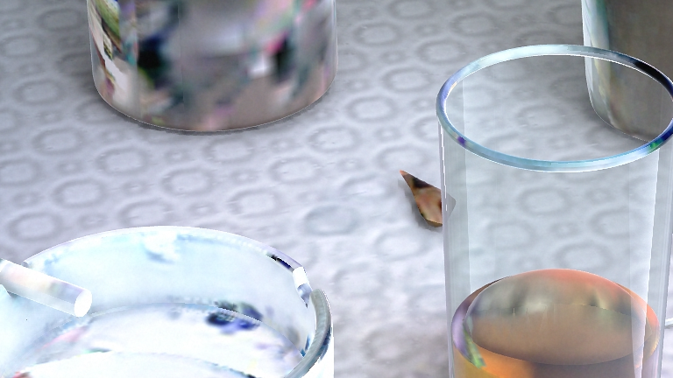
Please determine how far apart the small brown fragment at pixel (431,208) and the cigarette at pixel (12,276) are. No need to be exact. 5 inches
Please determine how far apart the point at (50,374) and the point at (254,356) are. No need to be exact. 2 inches
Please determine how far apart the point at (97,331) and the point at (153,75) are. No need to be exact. 5 inches
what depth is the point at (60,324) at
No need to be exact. 28 inches
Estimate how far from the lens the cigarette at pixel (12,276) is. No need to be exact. 27 inches
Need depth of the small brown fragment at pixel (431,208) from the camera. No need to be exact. 30 inches
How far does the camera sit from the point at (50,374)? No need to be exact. 27 inches
